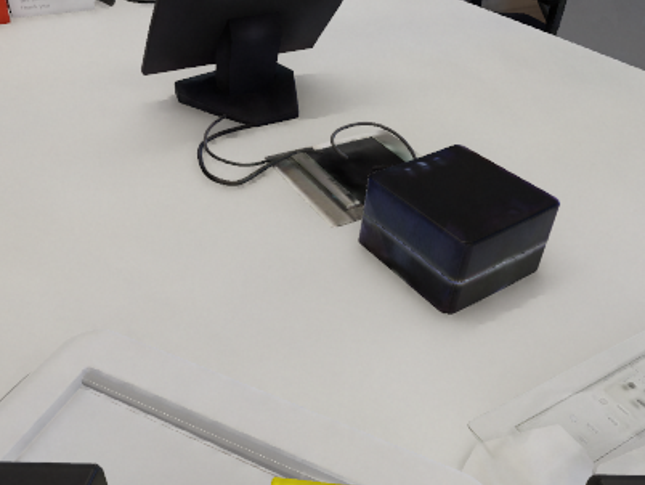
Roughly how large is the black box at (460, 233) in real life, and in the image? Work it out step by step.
Real size ~ 15.9 cm
Edge pixels: (367, 181), (531, 272)
Size in pixels = sqrt((531 - 367)**2 + (272 - 181)**2) = 188 px
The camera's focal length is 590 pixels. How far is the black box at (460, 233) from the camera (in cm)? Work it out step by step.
Depth = focal length * real size / size in pixels = 590 * 15.9 / 188 = 49.9 cm
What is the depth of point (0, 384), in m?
0.400
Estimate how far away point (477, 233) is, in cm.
44.2
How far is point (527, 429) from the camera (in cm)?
38.2
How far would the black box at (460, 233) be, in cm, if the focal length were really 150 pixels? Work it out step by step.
Depth = focal length * real size / size in pixels = 150 * 15.9 / 188 = 12.7 cm
